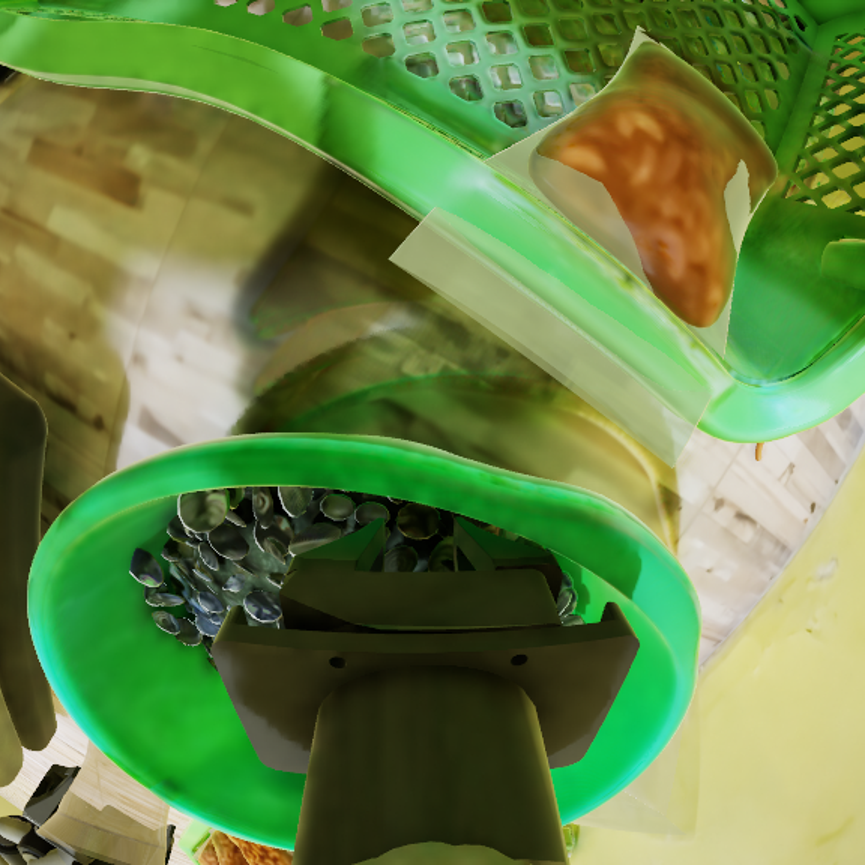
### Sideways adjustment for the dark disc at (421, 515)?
right: 0.001 meters

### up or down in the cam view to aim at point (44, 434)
up

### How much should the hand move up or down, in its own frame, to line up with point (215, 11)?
up: 0.262 meters

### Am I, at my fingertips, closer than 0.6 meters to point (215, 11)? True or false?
true

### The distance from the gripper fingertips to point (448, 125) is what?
0.182 meters

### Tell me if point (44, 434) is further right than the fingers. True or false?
false

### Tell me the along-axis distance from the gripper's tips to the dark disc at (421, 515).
0.012 meters

